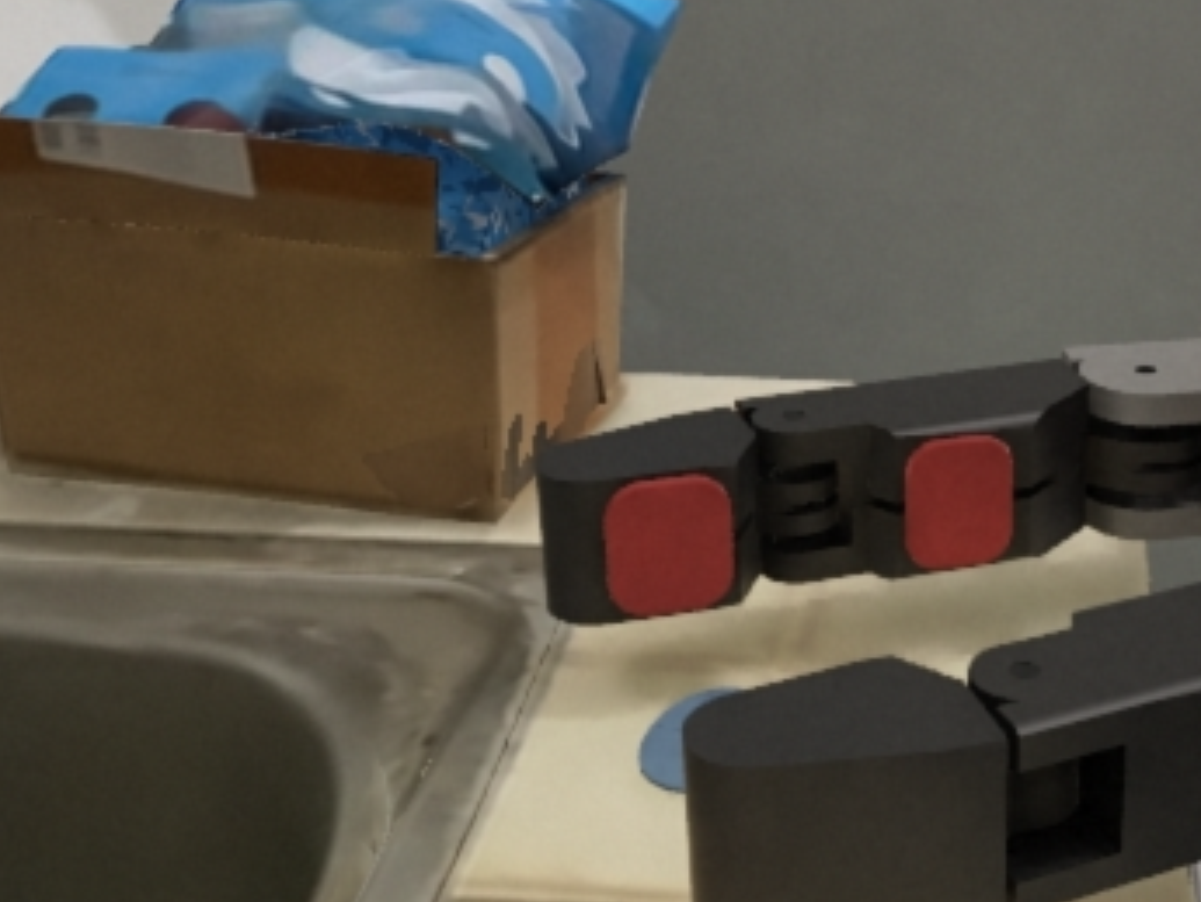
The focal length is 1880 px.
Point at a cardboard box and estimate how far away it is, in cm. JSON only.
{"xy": [99, 329], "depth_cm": 56.4}
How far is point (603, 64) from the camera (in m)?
0.584
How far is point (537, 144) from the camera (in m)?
0.531
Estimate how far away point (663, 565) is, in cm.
44.4
